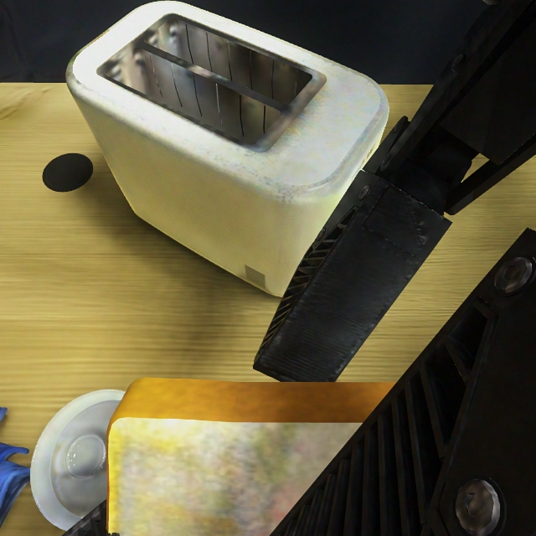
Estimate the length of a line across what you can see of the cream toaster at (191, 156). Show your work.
True size ≈ 19.5 cm
Opposite edges: (151, 224), (266, 33)
Apparent size = sqrt((266 - 151)^2 + (224 - 33)^2) = 223 px
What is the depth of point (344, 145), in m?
0.24
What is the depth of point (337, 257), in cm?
11.0
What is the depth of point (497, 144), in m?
0.09
